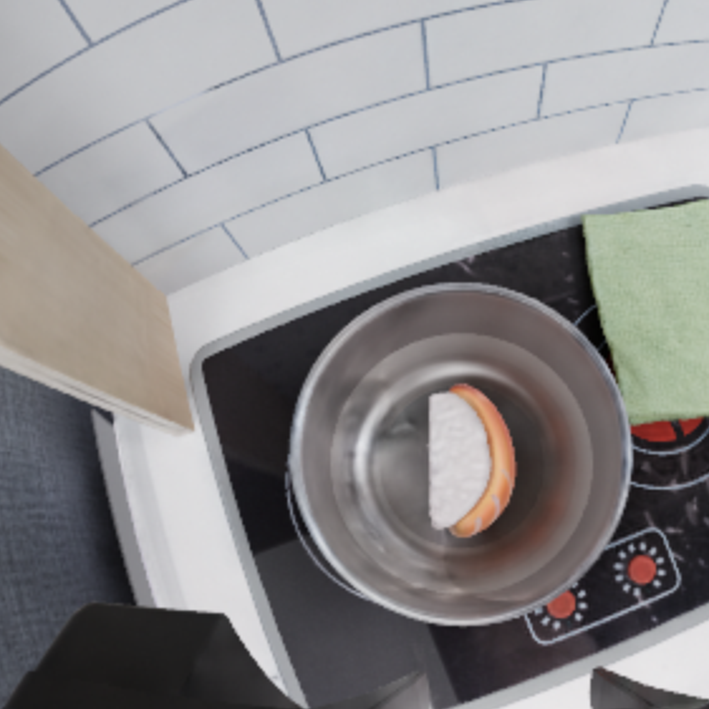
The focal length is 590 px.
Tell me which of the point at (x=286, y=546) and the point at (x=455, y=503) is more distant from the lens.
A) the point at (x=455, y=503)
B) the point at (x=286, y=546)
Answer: B
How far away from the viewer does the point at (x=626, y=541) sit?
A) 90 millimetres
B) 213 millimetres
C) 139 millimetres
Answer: B
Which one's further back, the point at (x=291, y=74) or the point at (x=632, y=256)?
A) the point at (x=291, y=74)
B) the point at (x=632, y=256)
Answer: B
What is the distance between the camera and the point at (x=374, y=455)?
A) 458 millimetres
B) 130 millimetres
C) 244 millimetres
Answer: C
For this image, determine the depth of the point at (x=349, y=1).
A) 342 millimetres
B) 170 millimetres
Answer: B
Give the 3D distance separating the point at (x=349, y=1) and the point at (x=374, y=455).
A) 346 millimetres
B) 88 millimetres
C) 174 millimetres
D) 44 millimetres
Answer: C
